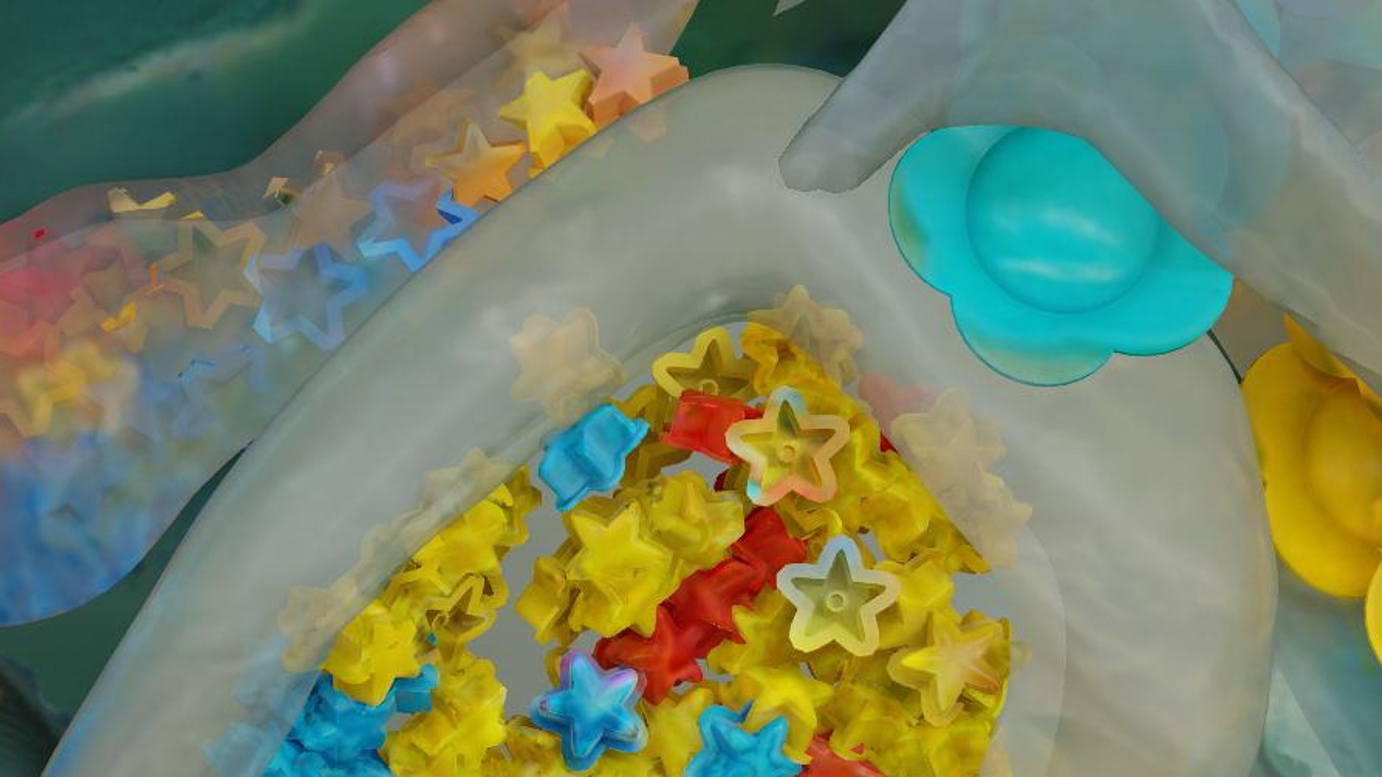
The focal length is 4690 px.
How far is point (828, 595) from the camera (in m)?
1.04
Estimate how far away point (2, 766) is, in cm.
106.9
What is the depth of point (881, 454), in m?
1.05
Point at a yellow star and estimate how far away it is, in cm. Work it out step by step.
Location: (831, 581)
Edge pixels: (828, 541), (855, 656)
Size in pixels = √((855 − 828)² + (656 − 541)²) = 118 px
Real size ≈ 2.6 cm
Depth = focal length × real size ÷ size in pixels = 4690 × 2.6 ÷ 118 = 103.3 cm
